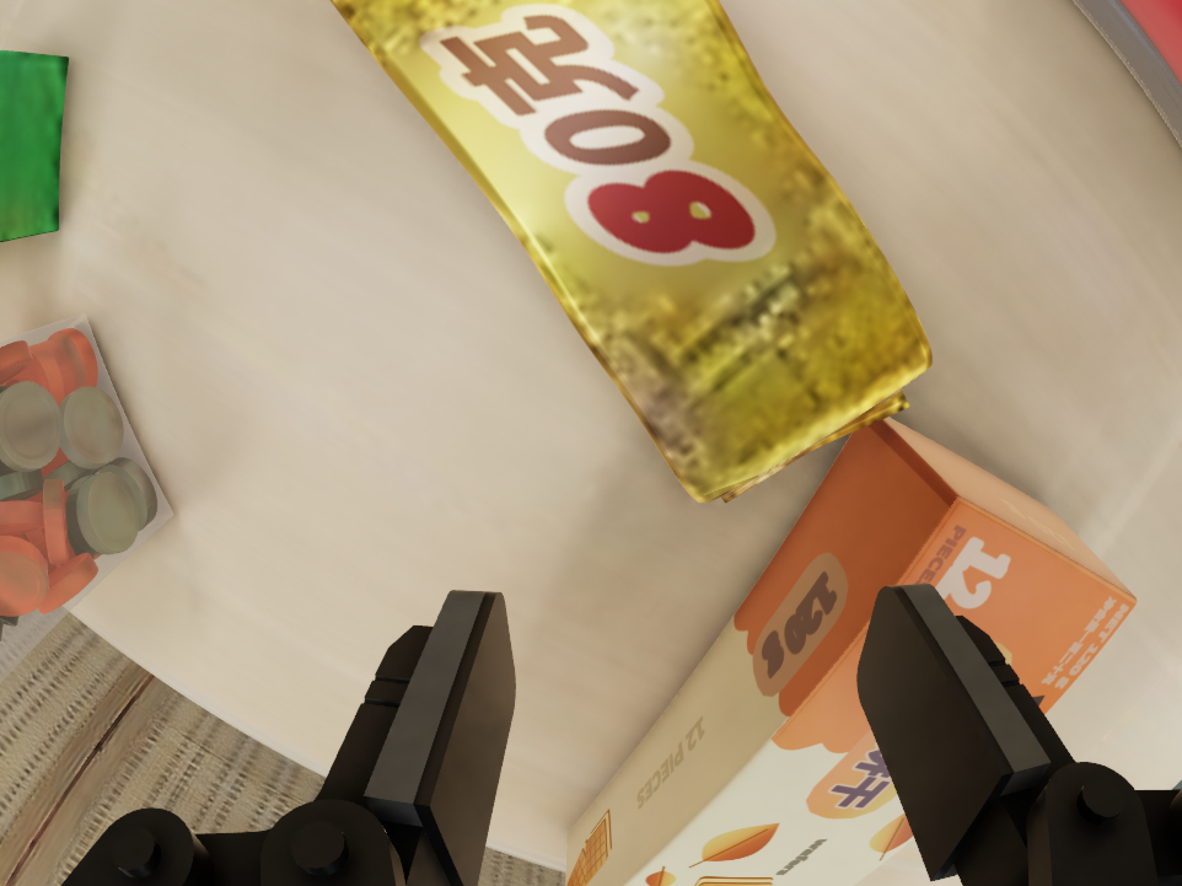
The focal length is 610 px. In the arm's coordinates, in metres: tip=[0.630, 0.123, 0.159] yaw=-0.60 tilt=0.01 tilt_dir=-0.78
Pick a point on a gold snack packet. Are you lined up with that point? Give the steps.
Gold snack packet: at (795, 320)
Where the gripper would land: (662, 429)
Offset right in the picture ≈ 0.022 m
Offset up in the picture ≈ 0.038 m
Picture right, in the arm's axes = (cos(yaw), sin(yaw)) = (cos(-0.60), sin(-0.60)) = (0.825, -0.565)
Picture up, in the arm's axes = (-sin(yaw), cos(yaw)) = (0.565, 0.825)
Move = offset right × picture right + offset up × picture up = 0.022 × (0.825, -0.565) + 0.038 × (0.565, 0.825) = (0.040, 0.019) m
New position = tip + move = (0.630, 0.123) + (0.040, 0.019) = (0.670, 0.142) m
Length of the move = √(0.040² + 0.019²) = 0.044 m
Lined up (within 0.02 m)? 0.044 ≥ 0.02, so no
